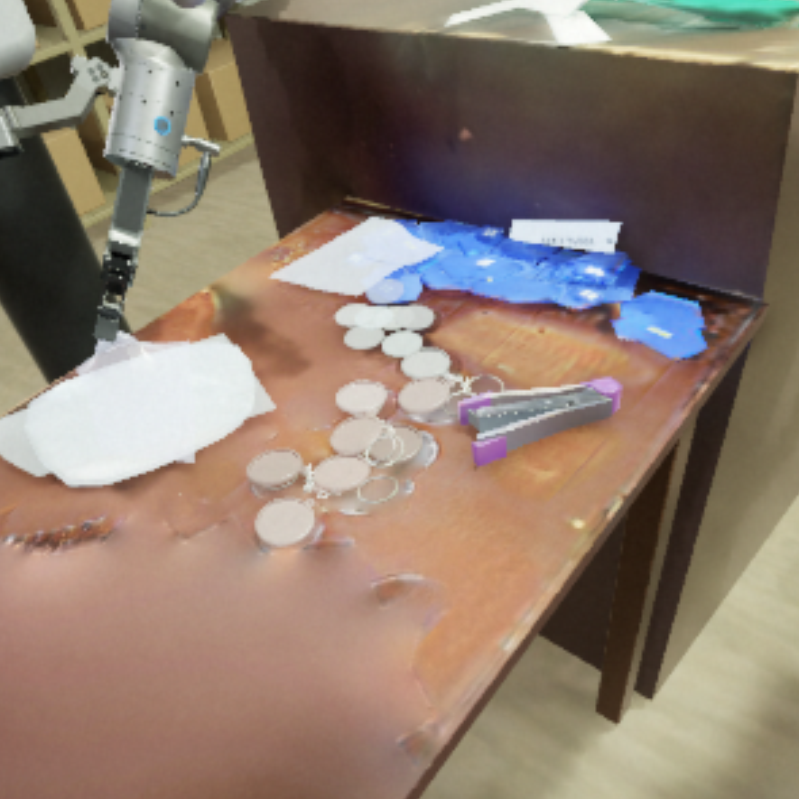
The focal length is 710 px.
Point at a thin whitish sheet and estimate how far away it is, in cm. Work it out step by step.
Position in the image: (142, 410)
Opposite edges: (87, 396), (191, 396)
Size in pixels = 191 - 87 = 104 px
Real size ≈ 9.1 cm
Distance = focal length · real size / size in pixels = 710 · 9.1 / 104 = 62.1 cm
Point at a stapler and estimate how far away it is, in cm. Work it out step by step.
Position in the image: (580, 404)
Opposite edges: (478, 430), (614, 379)
Size in pixels = √((614 - 478)² + (430 - 379)²) = 145 px
Real size ≈ 10.9 cm
Distance = focal length · real size / size in pixels = 710 · 10.9 / 145 = 53.4 cm
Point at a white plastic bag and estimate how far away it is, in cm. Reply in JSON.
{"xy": [28, 432], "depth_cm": 59.3}
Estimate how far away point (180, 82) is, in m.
0.568
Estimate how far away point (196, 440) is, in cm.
56.2
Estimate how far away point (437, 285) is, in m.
0.685
